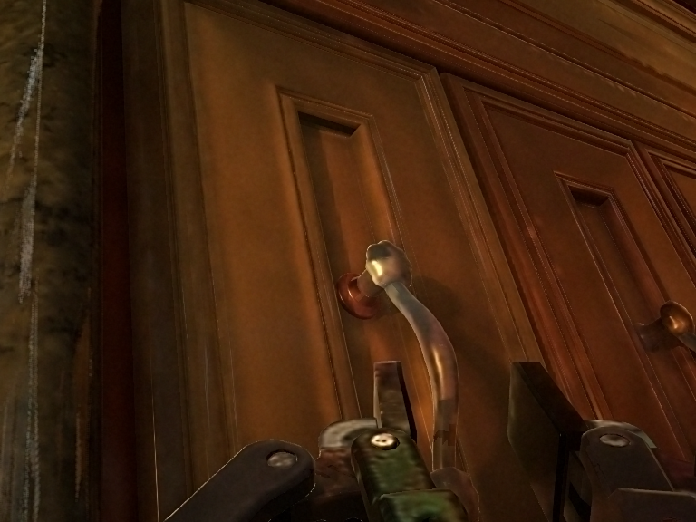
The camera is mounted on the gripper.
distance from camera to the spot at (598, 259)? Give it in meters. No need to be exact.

0.33 meters.

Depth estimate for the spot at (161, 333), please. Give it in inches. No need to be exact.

It's roughly 7 inches from the lens.

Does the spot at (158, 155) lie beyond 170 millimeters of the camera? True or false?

true

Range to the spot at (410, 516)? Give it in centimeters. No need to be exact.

It's 9 centimeters away.

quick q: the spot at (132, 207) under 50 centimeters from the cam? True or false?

true

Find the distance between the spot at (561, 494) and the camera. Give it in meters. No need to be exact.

Looks like 0.13 meters.

